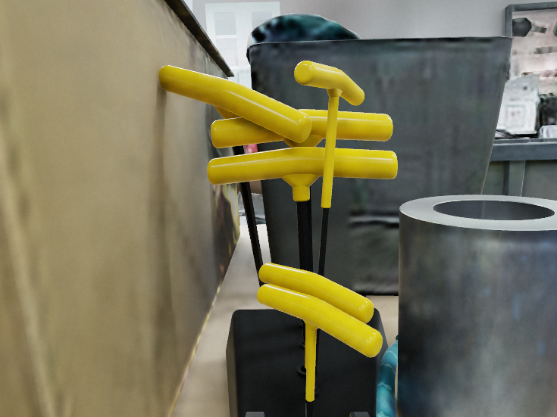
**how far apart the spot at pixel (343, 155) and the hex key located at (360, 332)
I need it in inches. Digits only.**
5.2

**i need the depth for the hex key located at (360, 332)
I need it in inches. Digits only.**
6.0

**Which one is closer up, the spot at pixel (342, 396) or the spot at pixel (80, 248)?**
spot at pixel (80, 248)

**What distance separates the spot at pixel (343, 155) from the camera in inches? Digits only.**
10.0

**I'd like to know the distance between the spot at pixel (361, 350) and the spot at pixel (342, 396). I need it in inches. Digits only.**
4.5

